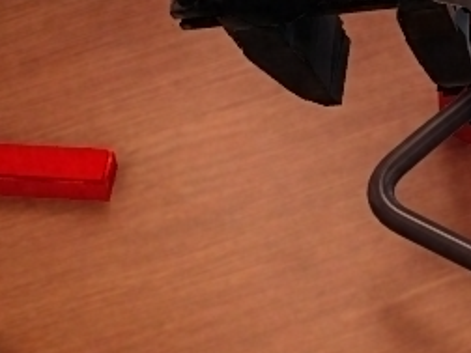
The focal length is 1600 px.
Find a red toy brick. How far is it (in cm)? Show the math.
Pixel: (86, 170)
Opposite edges: (43, 197), (46, 145)
Span in the image = √((46 − 43)² + (197 − 145)²) = 52 px
Real span ≈ 1.8 cm
Distance = focal length × real span / span in the image = 1600 × 1.8 / 52 = 55.4 cm
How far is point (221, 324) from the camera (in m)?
0.526
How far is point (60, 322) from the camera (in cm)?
53.0
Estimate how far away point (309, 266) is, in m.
0.538
